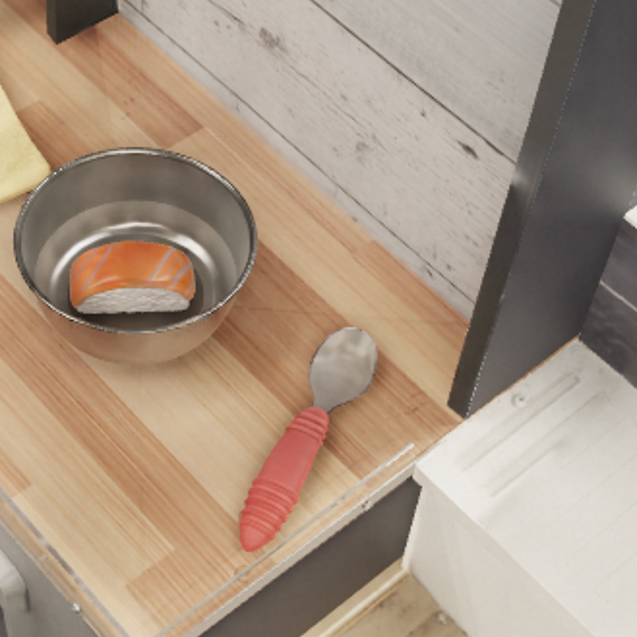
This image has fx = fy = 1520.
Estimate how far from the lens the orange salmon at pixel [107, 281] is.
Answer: The camera is 29.1 inches from the orange salmon at pixel [107, 281].
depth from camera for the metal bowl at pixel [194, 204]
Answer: Close to 30.6 inches.
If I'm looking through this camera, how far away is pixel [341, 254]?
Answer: Estimated at 31.3 inches.
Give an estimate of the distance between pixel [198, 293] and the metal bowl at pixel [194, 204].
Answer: approx 1.8 inches
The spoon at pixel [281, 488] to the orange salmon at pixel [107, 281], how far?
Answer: Straight line: 5.4 inches.
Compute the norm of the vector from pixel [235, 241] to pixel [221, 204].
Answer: 0.8 inches
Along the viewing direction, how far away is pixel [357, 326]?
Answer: I'd estimate 30.2 inches.
